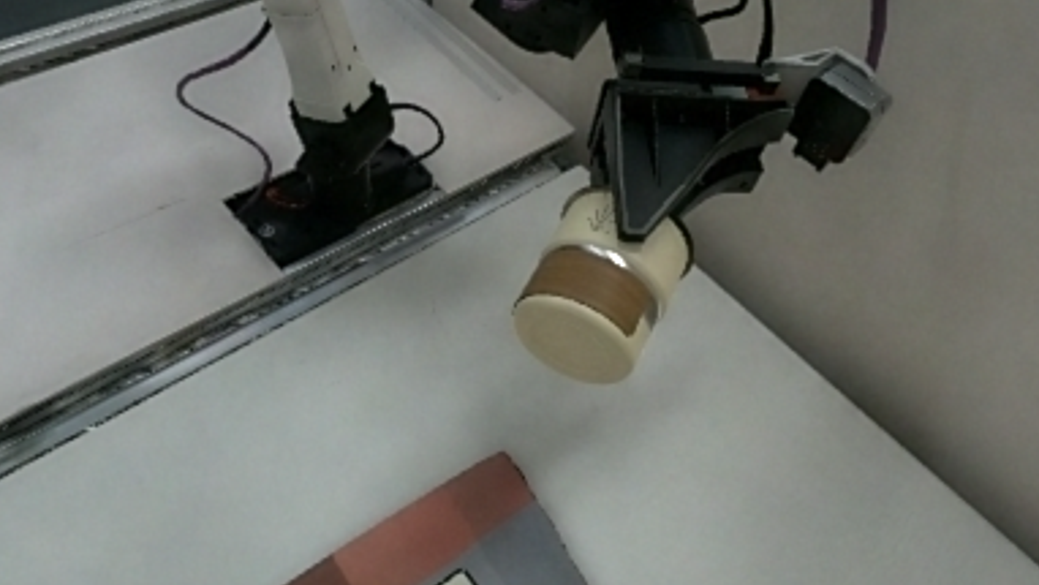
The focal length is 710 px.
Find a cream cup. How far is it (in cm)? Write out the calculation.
Location: (605, 300)
Opposite edges: (541, 255), (663, 316)
Apparent size = √((663 - 541)² + (316 - 255)²) = 136 px
Physical size ≈ 7.0 cm
Distance from the camera = focal length × physical size / apparent size = 710 × 7.0 / 136 = 36.5 cm
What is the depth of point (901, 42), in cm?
53.3
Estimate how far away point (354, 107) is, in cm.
63.9
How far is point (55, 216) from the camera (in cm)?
73.7
